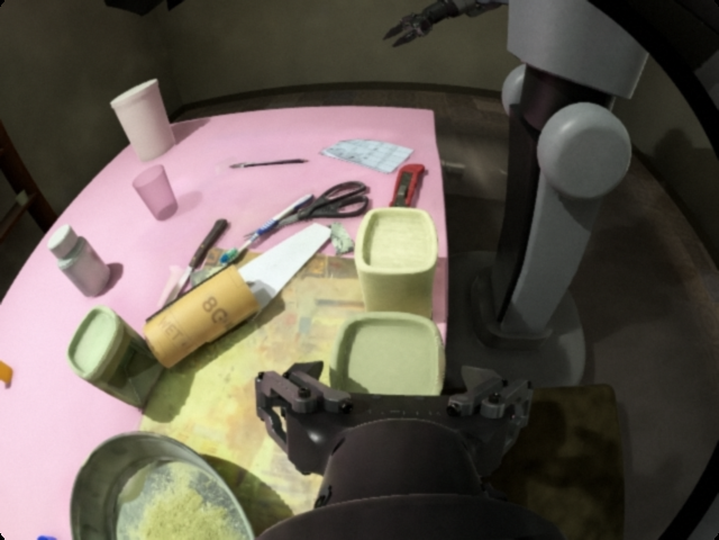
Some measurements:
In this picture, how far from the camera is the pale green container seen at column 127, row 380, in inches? About 10.9 in
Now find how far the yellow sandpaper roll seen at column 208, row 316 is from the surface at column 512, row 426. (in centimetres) About 29.3 cm
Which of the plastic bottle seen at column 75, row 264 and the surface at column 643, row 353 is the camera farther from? The surface at column 643, row 353
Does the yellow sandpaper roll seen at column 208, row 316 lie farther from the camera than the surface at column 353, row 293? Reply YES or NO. NO
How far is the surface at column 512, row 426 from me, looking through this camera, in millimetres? About 128 mm
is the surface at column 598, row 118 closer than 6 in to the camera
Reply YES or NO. NO
